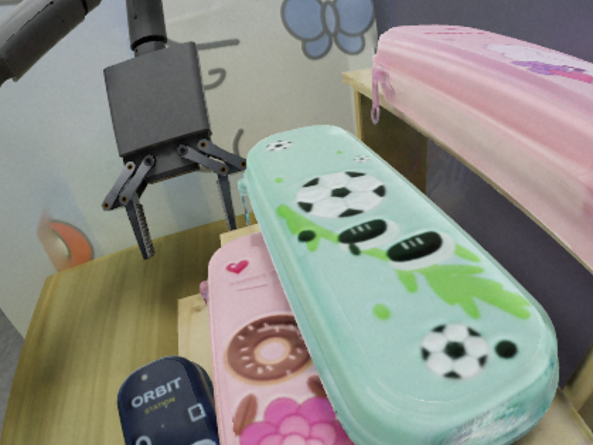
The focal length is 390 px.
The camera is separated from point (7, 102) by 0.461 m.
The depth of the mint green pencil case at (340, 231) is 0.146 m.
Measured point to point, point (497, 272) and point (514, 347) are 0.031 m apart.
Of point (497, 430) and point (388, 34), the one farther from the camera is point (388, 34).
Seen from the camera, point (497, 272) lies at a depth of 0.114 m.
